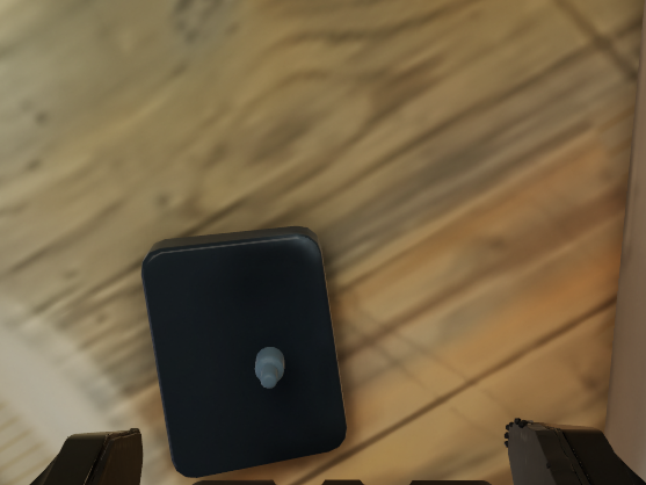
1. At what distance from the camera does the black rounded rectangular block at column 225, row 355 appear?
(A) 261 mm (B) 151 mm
A
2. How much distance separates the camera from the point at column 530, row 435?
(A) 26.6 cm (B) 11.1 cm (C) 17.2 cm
C
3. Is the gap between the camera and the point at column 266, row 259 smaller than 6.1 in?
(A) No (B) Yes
A
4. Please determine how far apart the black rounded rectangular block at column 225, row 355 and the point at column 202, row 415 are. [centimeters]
1.8 cm.
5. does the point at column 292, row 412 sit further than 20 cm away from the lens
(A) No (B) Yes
B
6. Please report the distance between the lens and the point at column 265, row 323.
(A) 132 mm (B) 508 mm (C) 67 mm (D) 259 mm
D
